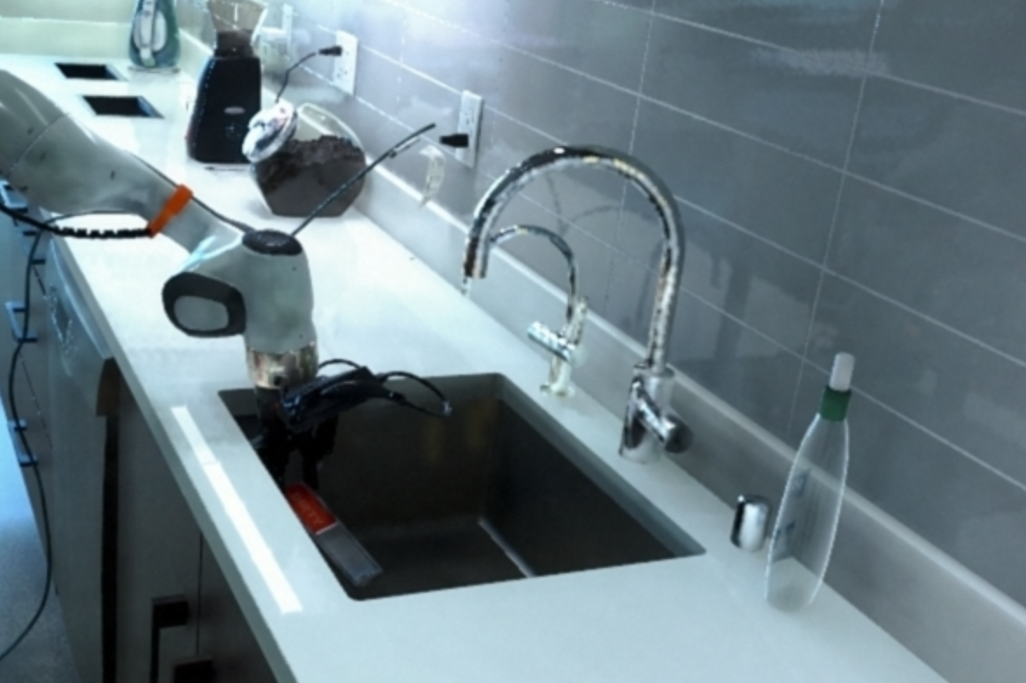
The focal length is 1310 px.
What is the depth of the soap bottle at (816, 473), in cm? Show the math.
Real size ≈ 26.8 cm
Edge pixels: (786, 611), (844, 353)
Size in pixels = sqrt((844 - 786)^2 + (611 - 353)^2) = 264 px
Depth = focal length * real size / size in pixels = 1310 * 26.8 / 264 = 133.0 cm
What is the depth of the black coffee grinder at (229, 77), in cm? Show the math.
Real size ≈ 33.8 cm
Edge pixels: (217, 163), (240, 5)
Size in pixels = sqrt((240 - 217)^2 + (163 - 5)^2) = 160 px
Depth = focal length * real size / size in pixels = 1310 * 33.8 / 160 = 276.7 cm
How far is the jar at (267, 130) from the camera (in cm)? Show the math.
Real size ≈ 12.6 cm
Edge pixels: (245, 153), (292, 106)
Size in pixels = sqrt((292 - 245)^2 + (153 - 106)^2) = 66 px
Depth = focal length * real size / size in pixels = 1310 * 12.6 / 66 = 250.1 cm
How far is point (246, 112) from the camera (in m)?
2.817
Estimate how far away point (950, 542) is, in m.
1.238
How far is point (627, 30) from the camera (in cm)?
170.3
